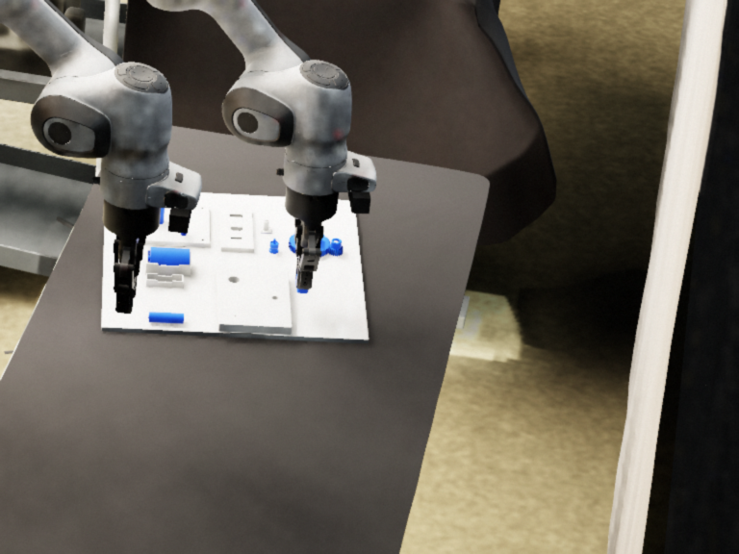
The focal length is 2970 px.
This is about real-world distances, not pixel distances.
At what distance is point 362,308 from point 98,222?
1.446 ft

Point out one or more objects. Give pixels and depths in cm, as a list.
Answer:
- thick blue cylinder [184,254]: 435.5 cm

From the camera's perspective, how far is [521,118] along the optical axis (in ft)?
17.551

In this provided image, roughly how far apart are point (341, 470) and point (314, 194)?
0.412m

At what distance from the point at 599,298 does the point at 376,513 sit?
6.636 ft

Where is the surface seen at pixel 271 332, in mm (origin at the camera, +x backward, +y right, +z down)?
(-4256, -140, 79)

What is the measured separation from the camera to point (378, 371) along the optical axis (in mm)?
4217

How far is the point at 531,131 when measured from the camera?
5357 millimetres

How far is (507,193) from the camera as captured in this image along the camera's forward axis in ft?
17.790

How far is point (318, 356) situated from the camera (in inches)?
166.73

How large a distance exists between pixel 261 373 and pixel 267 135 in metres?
0.338

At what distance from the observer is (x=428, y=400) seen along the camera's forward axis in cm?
416.9

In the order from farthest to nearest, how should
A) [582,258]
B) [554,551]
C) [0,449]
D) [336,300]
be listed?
[582,258] → [554,551] → [336,300] → [0,449]

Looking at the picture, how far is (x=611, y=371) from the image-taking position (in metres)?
5.678

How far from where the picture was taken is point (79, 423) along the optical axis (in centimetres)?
404.2

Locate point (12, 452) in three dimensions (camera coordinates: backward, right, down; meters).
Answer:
(-3.973, -0.477, 0.235)

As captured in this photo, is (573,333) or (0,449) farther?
(573,333)

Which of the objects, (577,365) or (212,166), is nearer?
(212,166)
